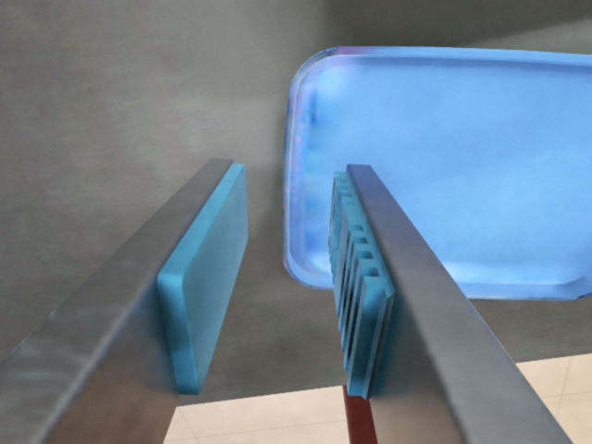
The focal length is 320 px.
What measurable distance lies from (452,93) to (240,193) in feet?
0.220

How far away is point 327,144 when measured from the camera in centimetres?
9.8

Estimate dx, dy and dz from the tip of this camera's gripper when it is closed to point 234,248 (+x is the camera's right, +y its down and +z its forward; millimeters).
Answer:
(-11, 10, -15)

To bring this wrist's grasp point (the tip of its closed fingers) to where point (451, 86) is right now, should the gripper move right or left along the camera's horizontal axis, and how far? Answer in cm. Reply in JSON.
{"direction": "right", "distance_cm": 4.5}

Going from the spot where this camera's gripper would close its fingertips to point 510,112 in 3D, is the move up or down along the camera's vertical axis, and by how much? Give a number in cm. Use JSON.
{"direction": "up", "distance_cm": 2.7}

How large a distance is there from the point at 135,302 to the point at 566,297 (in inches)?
5.53

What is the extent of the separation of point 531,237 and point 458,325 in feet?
0.341

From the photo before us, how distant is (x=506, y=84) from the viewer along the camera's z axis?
8.9 cm

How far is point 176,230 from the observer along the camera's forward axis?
45mm

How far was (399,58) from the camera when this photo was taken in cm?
8.7

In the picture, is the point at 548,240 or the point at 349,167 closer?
the point at 349,167

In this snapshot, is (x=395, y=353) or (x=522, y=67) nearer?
(x=395, y=353)

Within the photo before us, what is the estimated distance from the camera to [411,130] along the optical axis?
0.095m

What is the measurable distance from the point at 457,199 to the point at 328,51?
6.2cm

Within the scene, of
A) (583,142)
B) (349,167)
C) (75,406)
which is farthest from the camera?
(583,142)

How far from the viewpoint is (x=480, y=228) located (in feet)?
0.360

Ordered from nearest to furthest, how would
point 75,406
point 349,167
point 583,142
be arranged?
point 75,406 → point 349,167 → point 583,142

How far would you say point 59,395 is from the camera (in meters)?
0.023

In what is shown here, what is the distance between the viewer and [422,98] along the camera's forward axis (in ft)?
0.299

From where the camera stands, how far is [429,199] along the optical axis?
105mm

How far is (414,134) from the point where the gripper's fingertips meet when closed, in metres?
0.045

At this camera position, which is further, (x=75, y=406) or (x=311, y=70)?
(x=311, y=70)

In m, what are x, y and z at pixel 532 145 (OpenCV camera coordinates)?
(0.071, -0.023, 0.097)

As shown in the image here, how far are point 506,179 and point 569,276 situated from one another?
50 millimetres

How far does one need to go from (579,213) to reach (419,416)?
11.6 centimetres

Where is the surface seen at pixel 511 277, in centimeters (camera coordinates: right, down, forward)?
(8.0, 2.1, 11.9)

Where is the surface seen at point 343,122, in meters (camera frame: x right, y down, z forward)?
(0.014, -0.029, 0.094)
